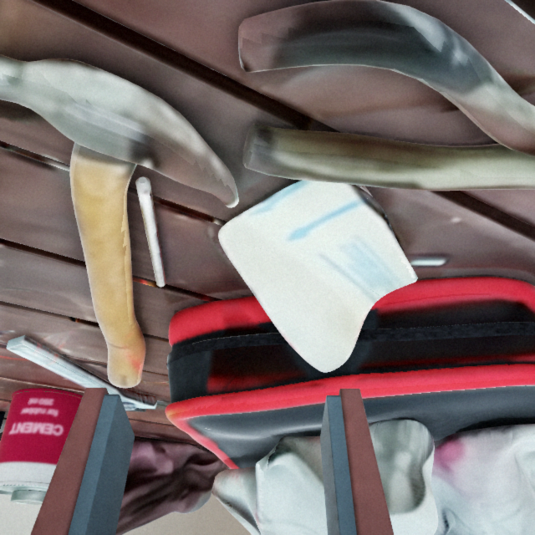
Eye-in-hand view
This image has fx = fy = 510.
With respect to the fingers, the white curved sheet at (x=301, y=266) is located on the right.
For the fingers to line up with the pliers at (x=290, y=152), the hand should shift 0.018 meters to the right.
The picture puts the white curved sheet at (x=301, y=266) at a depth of 0.247 meters.
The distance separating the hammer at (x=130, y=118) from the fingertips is 0.094 meters.
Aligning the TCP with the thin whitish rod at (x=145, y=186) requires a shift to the left.
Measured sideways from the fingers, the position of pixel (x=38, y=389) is 0.189 meters to the left.
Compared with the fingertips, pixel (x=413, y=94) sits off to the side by 0.059 meters to the right.
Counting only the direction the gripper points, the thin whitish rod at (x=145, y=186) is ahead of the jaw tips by 0.110 meters.
